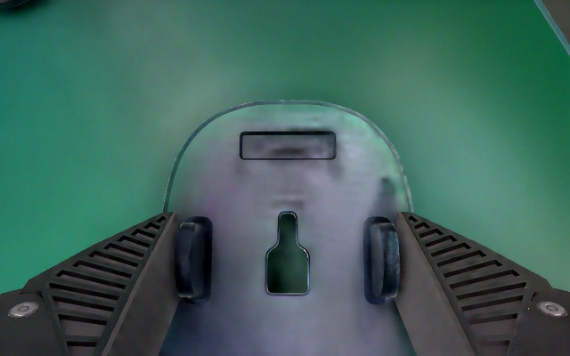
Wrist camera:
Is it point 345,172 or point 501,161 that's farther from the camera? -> point 501,161
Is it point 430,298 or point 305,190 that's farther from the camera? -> point 305,190
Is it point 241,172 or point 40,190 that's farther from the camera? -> point 40,190
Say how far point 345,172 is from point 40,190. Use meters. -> 0.124 m
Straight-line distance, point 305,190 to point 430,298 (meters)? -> 0.062 m
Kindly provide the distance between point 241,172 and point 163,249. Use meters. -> 0.045 m
